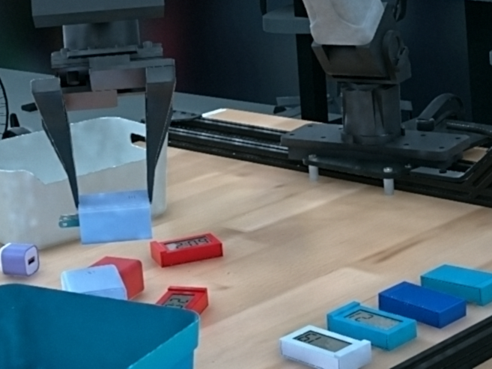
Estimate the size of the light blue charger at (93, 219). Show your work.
Actual size ≈ 7.1 cm
Endpoints: (59, 222), (150, 214)
Apparent size = √((150 - 59)² + (222 - 214)²) = 91 px
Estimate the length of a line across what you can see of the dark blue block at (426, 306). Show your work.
Actual size ≈ 6.7 cm
Endpoints: (379, 292), (462, 317)
Apparent size = √((462 - 379)² + (317 - 292)²) = 87 px
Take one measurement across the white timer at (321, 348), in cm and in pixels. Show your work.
Actual size ≈ 6.9 cm
Endpoints: (280, 338), (370, 361)
Apparent size = √((370 - 280)² + (361 - 338)²) = 93 px
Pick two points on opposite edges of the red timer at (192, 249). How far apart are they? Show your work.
Actual size ≈ 6.7 cm
Endpoints: (151, 255), (222, 245)
Apparent size = √((222 - 151)² + (255 - 245)²) = 72 px
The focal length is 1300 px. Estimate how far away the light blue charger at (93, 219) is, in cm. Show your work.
Distance = focal length × actual size / apparent size = 1300 × 7.1 / 91 = 101.4 cm
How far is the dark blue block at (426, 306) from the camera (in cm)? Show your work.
Distance = focal length × actual size / apparent size = 1300 × 6.7 / 87 = 100.1 cm
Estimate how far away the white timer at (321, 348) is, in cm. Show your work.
Distance = focal length × actual size / apparent size = 1300 × 6.9 / 93 = 96.5 cm
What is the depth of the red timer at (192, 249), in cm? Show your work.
Distance = focal length × actual size / apparent size = 1300 × 6.7 / 72 = 121.0 cm
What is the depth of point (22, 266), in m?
1.20
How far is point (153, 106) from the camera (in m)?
0.94
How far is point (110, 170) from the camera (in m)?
1.30
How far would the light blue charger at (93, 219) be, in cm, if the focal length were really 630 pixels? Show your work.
Distance = focal length × actual size / apparent size = 630 × 7.1 / 91 = 49.2 cm
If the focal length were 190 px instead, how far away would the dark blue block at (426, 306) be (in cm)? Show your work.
Distance = focal length × actual size / apparent size = 190 × 6.7 / 87 = 14.6 cm
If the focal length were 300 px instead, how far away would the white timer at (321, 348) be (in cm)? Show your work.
Distance = focal length × actual size / apparent size = 300 × 6.9 / 93 = 22.3 cm
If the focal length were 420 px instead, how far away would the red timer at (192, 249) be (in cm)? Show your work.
Distance = focal length × actual size / apparent size = 420 × 6.7 / 72 = 39.1 cm
